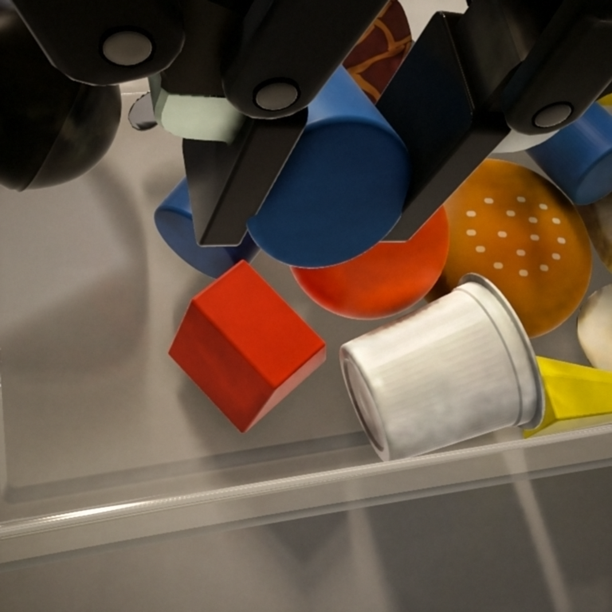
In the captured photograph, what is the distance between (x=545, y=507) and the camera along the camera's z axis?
25.5 cm

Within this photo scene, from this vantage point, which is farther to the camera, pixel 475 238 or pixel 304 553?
pixel 475 238

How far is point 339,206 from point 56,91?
5.01 inches

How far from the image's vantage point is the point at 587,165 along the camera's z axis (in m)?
0.258

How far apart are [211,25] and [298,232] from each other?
47mm

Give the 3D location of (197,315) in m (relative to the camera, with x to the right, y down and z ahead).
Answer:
(-0.031, 0.003, 0.224)

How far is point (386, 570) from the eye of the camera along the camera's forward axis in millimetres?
239

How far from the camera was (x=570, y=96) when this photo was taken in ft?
0.340

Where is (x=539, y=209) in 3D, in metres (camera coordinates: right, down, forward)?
(0.080, -0.033, 0.269)

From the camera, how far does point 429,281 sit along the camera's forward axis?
0.766 ft

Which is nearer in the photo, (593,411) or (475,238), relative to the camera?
(593,411)

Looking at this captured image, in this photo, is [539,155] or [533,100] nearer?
[533,100]

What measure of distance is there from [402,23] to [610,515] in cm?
18.1

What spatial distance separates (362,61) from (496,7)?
0.547 ft

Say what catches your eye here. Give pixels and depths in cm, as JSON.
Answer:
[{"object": "red block", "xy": [235, 325], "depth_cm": 22.1}, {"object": "silvery white container", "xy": [453, 386], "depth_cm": 21.5}]

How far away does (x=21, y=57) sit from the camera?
217 mm

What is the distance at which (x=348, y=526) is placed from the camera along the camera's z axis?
0.242 metres

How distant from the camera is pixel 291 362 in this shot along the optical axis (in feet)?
0.721
